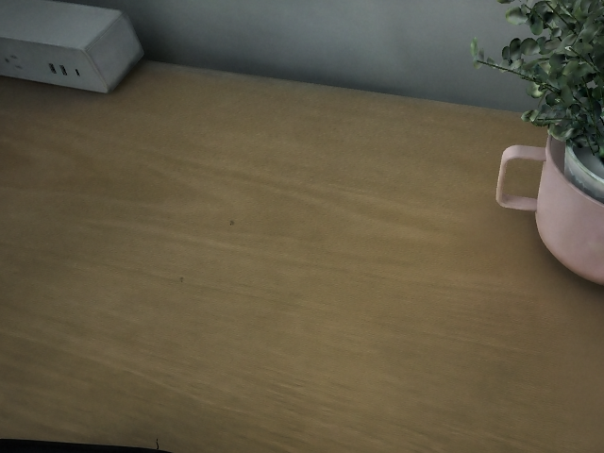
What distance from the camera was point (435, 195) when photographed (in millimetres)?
559

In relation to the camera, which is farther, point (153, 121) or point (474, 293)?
point (153, 121)

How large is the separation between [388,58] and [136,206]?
29.5 centimetres

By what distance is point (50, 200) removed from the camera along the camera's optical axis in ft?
1.940

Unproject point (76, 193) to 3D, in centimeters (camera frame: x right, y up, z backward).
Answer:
(-20.3, 2.9, -59.5)

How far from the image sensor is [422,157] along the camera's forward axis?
59.4 centimetres

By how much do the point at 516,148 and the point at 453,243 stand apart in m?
0.092

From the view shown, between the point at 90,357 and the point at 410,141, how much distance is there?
0.335 metres

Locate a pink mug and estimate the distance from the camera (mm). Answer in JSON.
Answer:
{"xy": [569, 207], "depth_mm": 443}

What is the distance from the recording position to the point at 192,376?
17.97 inches

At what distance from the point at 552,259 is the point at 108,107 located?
1.500 feet

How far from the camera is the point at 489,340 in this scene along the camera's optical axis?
458mm

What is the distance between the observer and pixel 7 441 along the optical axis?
0.360 metres

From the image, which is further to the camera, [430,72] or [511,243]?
[430,72]

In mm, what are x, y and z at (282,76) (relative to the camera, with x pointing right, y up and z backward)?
(-22, 167, -734)

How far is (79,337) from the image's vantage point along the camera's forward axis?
1.595 ft

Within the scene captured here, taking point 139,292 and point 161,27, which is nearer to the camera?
point 139,292

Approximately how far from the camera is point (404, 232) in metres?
0.533
